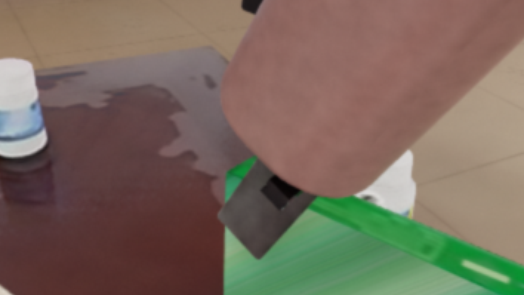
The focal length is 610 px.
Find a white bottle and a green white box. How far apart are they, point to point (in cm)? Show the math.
White bottle: at (3, 103), depth ≈ 49.9 cm
Green white box: at (326, 294), depth ≈ 24.6 cm
Offset across the image ≈ 25.9 cm
Depth offset = 49.9 − 24.6 = 25.3 cm
Distance = √(offset across the image² + depth offset²) = √(25.9² + 25.3²) = 36.2 cm
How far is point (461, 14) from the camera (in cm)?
10.7
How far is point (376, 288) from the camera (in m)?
0.229
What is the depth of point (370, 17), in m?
0.114
